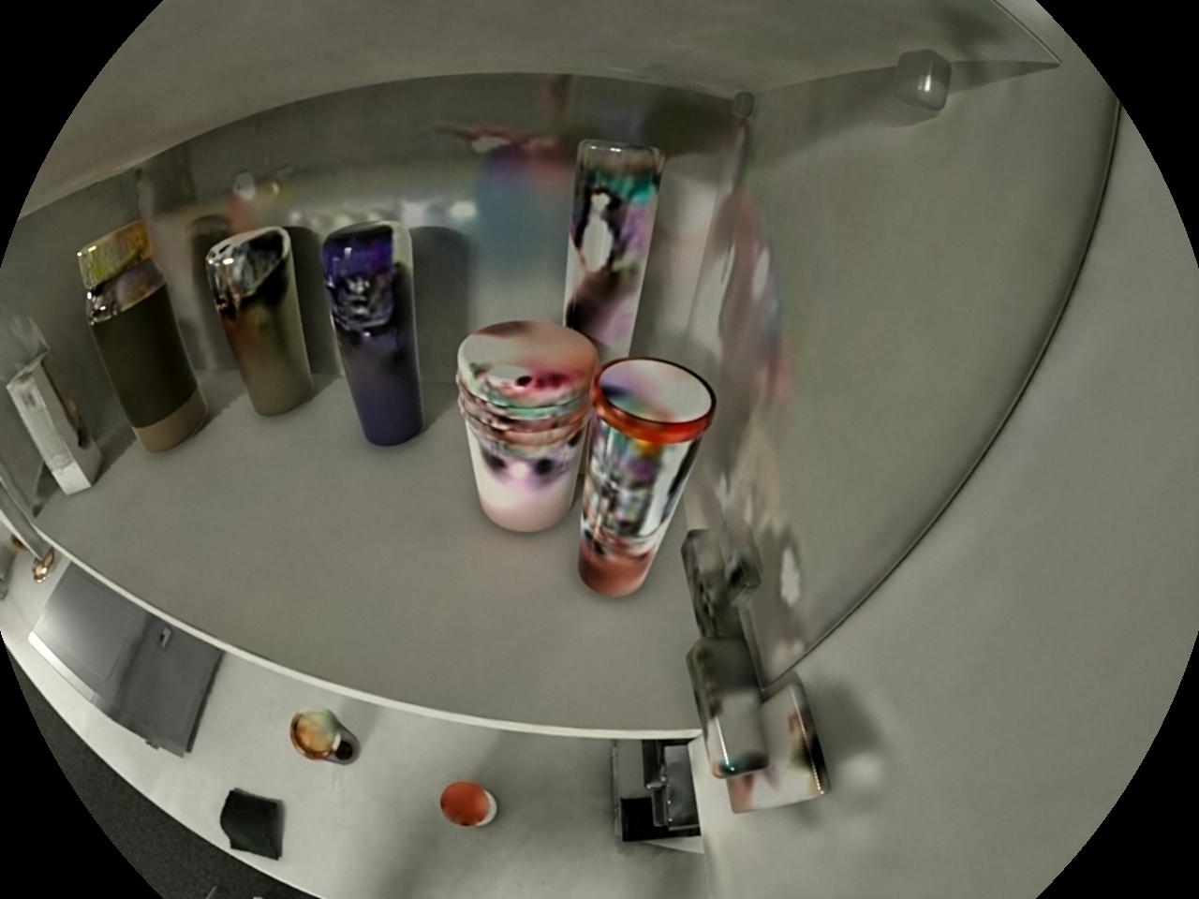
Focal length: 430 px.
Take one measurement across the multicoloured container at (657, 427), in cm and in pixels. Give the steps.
Actual span ~ 3.9 cm
Opposite edges: (585, 473), (686, 481)
Apparent span = sqrt((686 - 585)**2 + (481 - 473)**2) = 101 px
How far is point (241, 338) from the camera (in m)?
0.227
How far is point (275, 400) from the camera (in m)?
0.270
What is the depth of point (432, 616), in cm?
18.7
